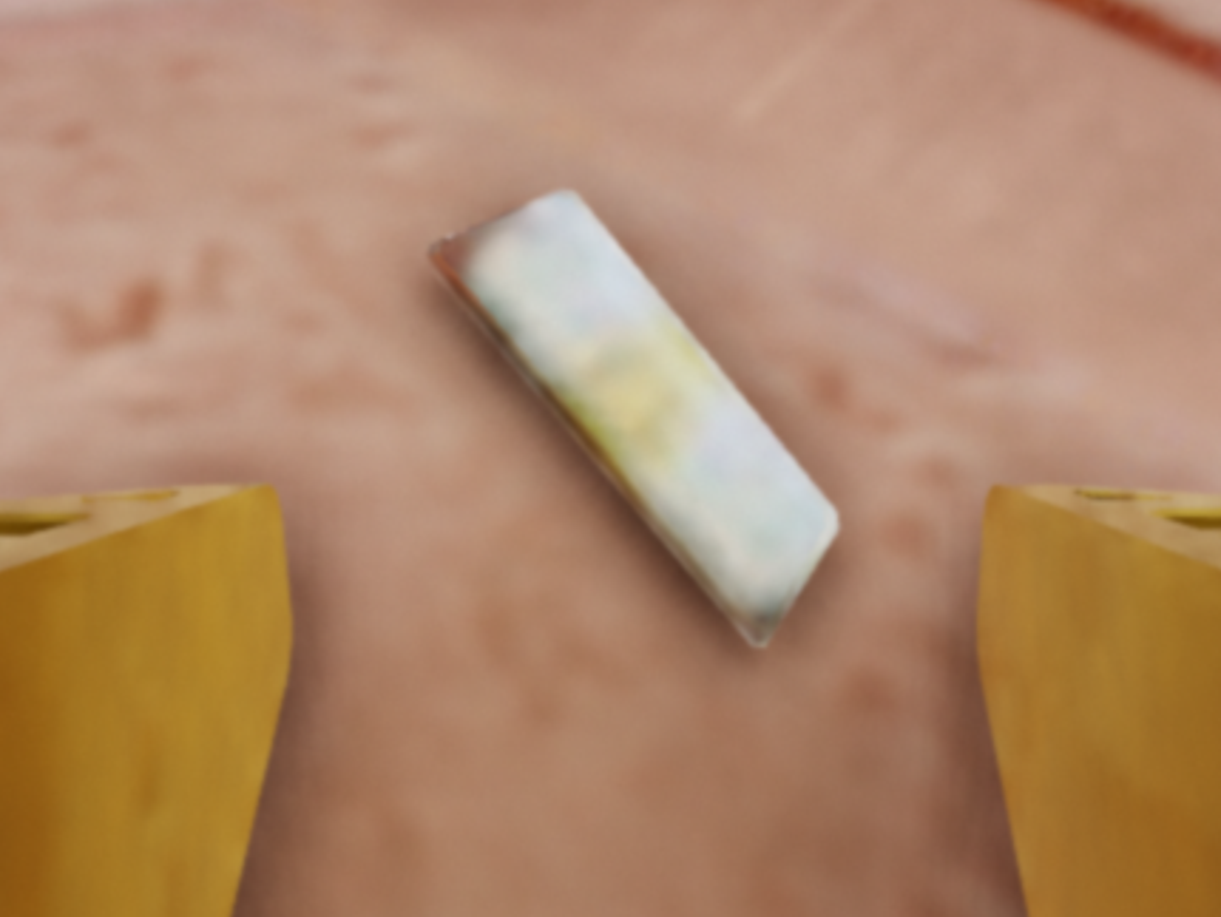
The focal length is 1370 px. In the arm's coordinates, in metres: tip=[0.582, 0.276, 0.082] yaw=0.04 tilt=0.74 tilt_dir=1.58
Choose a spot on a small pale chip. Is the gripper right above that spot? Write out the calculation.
Small pale chip: pixel (606, 353)
Going straight down, the gripper lands at: (634, 578)
Offset right in the image: about -0.002 m
Offset up in the image: about 0.017 m
Image right, in the arm's axes = (cos(yaw), sin(yaw)) = (cos(0.04), sin(0.04)) = (0.999, 0.040)
Image up, in the arm's axes = (-sin(yaw), cos(yaw)) = (-0.040, 0.999)
Move = offset right * image right + offset up * image up = -0.002 * (0.999, 0.040) + 0.017 * (-0.040, 0.999) = (-0.003, 0.017) m
Goal = tip + move = (0.582, 0.276) + (-0.003, 0.017) = (0.579, 0.293) m
Length of the move = sqrt((-0.003)^2 + 0.017^2) = 0.017 m
Lined up (within 0.02 m)? 0.017 < 0.02, so yes
